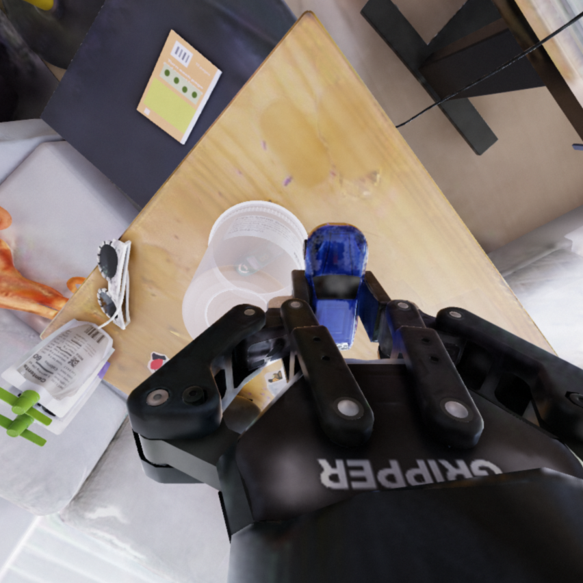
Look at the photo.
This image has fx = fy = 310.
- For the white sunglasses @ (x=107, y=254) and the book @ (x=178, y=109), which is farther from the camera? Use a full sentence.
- Comparing the white sunglasses @ (x=107, y=254) with the book @ (x=178, y=109), the object at greater depth is the book.
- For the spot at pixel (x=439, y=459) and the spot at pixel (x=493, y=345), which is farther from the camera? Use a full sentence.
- Comparing the spot at pixel (x=439, y=459) with the spot at pixel (x=493, y=345), the object at greater depth is the spot at pixel (x=493, y=345).
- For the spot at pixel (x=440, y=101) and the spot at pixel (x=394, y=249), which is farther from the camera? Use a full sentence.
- Comparing the spot at pixel (x=440, y=101) with the spot at pixel (x=394, y=249), the object at greater depth is the spot at pixel (x=440, y=101).
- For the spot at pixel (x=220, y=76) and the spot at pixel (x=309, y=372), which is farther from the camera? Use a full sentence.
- Comparing the spot at pixel (x=220, y=76) with the spot at pixel (x=309, y=372), the object at greater depth is the spot at pixel (x=220, y=76).
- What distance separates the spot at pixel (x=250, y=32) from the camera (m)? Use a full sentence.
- Seen from the camera, the spot at pixel (x=250, y=32) lies at a depth of 0.669 m.
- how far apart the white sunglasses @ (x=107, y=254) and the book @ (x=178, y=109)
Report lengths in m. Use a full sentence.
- The actual distance between the white sunglasses @ (x=107, y=254) and the book @ (x=178, y=109) is close to 0.566 m.
